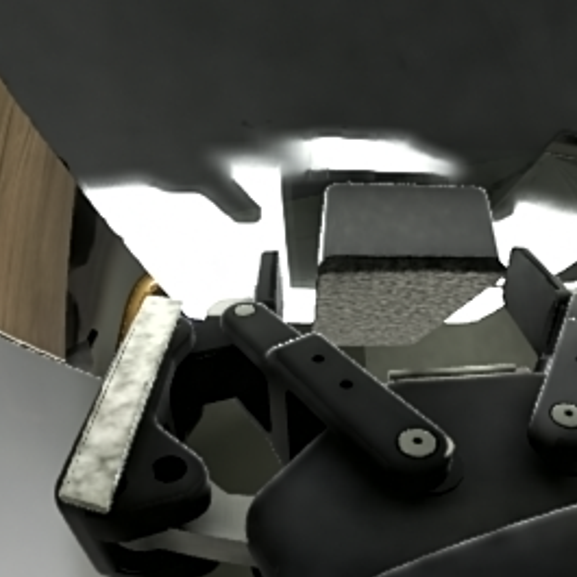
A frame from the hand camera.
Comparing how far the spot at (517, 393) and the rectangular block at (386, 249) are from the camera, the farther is the rectangular block at (386, 249).
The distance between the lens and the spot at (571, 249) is 18.7 cm.
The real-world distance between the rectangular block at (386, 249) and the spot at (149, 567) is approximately 9.5 cm.
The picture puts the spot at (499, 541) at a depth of 3.9 cm.
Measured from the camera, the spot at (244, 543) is 7.0 cm away.
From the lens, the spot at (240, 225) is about 17.1 cm away.
